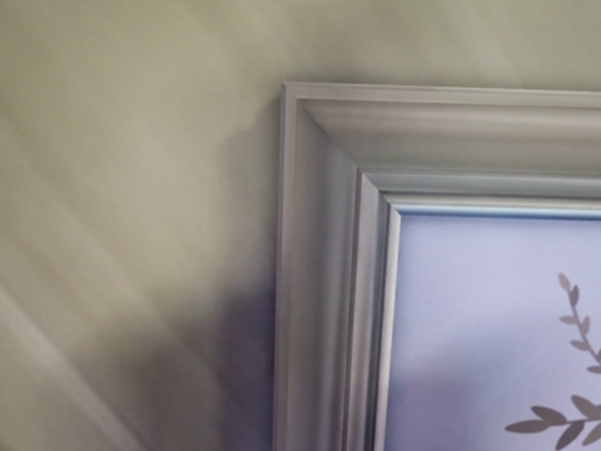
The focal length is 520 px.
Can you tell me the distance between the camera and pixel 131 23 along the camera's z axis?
115 millimetres

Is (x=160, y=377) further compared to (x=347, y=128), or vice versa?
(x=160, y=377)

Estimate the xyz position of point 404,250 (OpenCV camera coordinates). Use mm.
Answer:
(23, 6, 115)

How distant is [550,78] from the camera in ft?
0.392

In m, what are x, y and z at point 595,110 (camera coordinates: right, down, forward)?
(0.057, -0.022, 0.101)

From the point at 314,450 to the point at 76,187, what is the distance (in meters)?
0.083

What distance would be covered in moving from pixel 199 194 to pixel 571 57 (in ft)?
0.297

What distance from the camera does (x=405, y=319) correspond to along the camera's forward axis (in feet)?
0.386

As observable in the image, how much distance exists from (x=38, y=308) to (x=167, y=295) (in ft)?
0.106

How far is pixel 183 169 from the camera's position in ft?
0.398

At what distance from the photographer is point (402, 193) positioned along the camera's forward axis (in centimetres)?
10.9

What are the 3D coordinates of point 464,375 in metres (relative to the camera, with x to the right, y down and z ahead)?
(0.038, 0.035, 0.121)

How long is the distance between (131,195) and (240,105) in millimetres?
33

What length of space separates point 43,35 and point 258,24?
0.157 ft

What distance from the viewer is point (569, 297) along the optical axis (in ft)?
0.386

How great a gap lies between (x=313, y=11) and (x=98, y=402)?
0.357 feet

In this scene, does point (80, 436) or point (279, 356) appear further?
point (80, 436)

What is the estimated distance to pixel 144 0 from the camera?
114 mm

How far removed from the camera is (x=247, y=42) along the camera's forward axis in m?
0.117

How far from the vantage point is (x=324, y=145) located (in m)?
0.105
